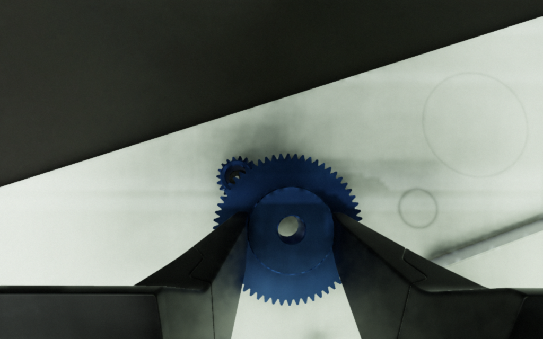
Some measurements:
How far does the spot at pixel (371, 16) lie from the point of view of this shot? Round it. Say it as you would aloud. seventeen centimetres
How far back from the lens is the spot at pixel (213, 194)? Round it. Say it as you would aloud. fifteen centimetres
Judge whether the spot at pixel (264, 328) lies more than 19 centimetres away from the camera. no
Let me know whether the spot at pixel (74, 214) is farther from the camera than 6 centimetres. yes
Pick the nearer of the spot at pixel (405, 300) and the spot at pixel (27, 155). the spot at pixel (405, 300)
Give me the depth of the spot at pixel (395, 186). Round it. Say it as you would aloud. fifteen centimetres
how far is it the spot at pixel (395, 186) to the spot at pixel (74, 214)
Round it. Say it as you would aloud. eighteen centimetres
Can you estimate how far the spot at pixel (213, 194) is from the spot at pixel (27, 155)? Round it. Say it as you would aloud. eleven centimetres
